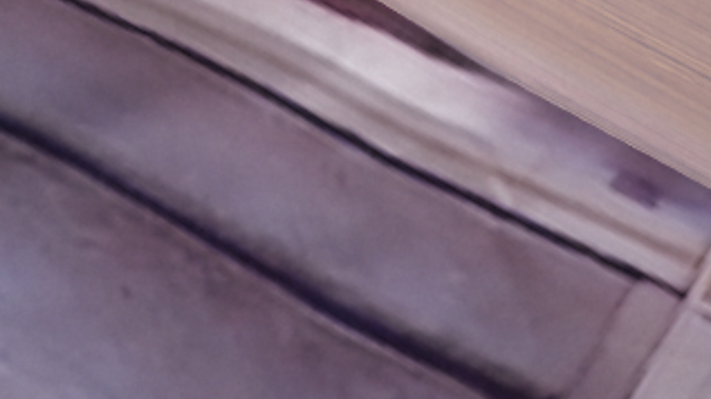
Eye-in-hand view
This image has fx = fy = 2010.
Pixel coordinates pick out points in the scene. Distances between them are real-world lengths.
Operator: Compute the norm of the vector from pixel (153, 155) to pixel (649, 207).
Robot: 154 mm
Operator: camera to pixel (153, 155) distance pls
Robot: 625 mm
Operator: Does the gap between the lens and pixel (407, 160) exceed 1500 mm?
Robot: no
